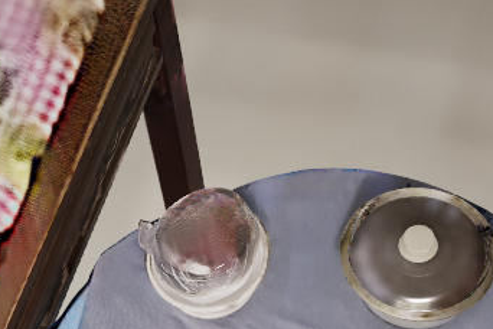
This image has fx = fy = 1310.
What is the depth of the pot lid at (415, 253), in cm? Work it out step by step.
Actual span ≈ 19.7 cm
Opposite edges: (350, 253), (485, 253)
Span in pixels = 485 - 350 = 135 px
Distance = focal length · actual span / span in pixels = 1310 · 19.7 / 135 = 191.2 cm
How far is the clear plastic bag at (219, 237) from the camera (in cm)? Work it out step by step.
Actual span ≈ 17.4 cm
Opposite edges: (155, 272), (255, 219)
Span in pixels = √((255 - 155)² + (272 - 219)²) = 113 px
Distance = focal length · actual span / span in pixels = 1310 · 17.4 / 113 = 201.7 cm
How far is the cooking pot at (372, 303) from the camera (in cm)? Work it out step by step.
Actual span ≈ 22.8 cm
Opposite edges: (358, 295), (481, 213)
Span in pixels = √((481 - 358)² + (295 - 213)²) = 148 px
Distance = focal length · actual span / span in pixels = 1310 · 22.8 / 148 = 201.8 cm
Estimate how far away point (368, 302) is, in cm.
196.6
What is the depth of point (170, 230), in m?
1.999
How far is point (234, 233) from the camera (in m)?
1.987
